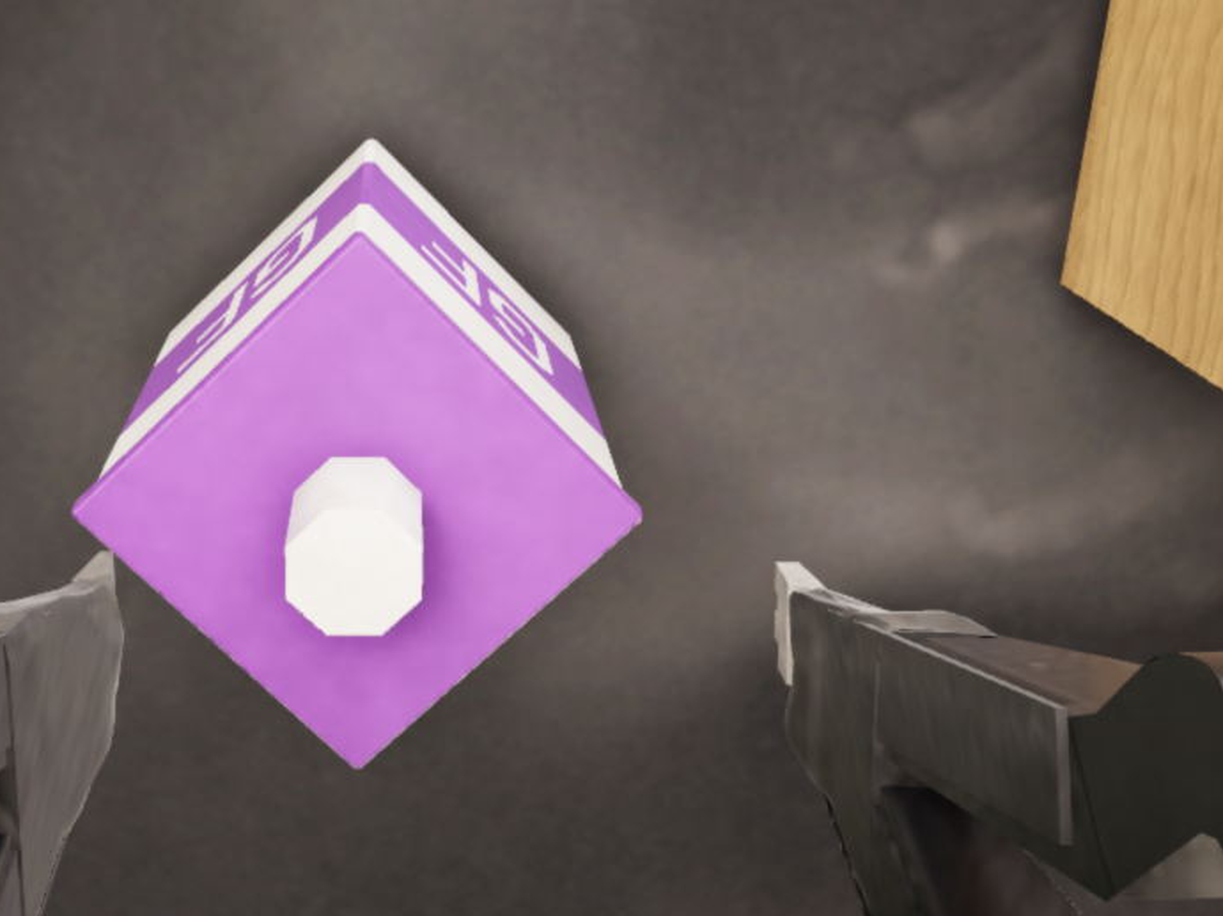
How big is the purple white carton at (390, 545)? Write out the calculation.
Actual size ≈ 5.2 cm
Opposite edges: (213, 368), (495, 650)
Apparent size = sqrt((495 - 213)^2 + (650 - 368)^2) = 399 px
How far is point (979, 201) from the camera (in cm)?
29.2
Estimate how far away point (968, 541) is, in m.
0.309
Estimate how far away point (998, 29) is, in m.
0.283
